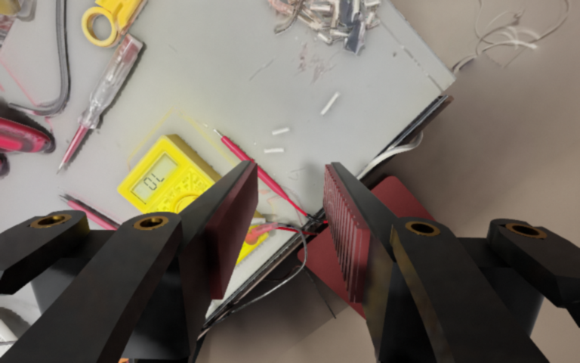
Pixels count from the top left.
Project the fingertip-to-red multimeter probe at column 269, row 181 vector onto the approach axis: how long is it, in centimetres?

10.3 cm

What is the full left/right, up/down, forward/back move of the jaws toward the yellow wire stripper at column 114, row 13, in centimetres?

13.9 cm left, 10.6 cm up and 10.5 cm forward

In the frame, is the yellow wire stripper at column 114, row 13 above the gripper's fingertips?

yes

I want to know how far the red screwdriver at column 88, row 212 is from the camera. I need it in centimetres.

24.8 cm

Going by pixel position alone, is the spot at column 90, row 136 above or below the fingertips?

above

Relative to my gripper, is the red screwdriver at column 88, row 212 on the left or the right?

left

